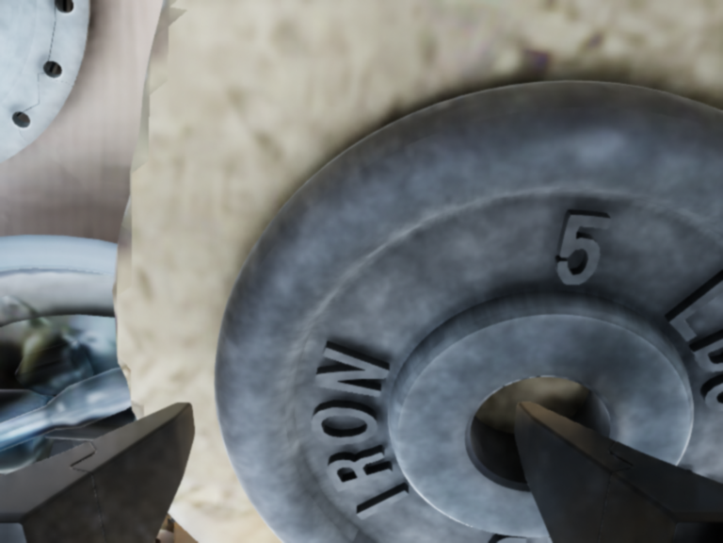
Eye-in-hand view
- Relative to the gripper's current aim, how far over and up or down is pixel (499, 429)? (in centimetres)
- 4.2 cm right, then 1.4 cm down.
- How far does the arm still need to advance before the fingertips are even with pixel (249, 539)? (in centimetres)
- 2.0 cm.
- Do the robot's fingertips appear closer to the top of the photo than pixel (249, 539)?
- Yes.
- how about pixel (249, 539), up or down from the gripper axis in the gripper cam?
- Down.
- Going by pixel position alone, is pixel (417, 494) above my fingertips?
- No.
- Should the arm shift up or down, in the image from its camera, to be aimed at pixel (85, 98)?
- Up.
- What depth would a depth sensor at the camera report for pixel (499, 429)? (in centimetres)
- 19.3 cm.
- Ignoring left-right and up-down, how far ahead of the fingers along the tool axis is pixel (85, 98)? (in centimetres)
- 24.3 cm.
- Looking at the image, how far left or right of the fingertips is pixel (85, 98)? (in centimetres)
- 15.8 cm left.
